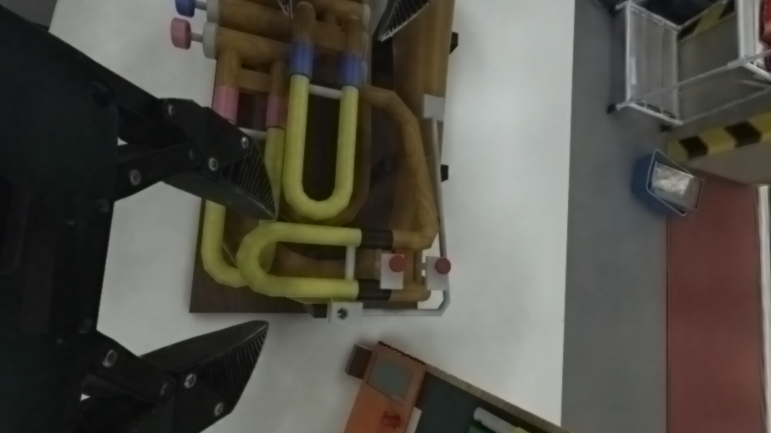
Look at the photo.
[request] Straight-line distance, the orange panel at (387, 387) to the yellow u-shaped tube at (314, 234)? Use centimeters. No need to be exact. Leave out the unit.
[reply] 20
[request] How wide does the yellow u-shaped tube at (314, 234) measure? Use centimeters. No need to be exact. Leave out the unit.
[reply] 5
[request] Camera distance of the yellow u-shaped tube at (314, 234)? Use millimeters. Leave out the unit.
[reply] 220
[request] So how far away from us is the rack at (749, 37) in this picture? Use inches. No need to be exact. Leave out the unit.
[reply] 52
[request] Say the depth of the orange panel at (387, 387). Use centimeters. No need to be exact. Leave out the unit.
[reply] 34
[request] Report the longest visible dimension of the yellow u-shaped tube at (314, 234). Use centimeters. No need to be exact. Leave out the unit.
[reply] 7
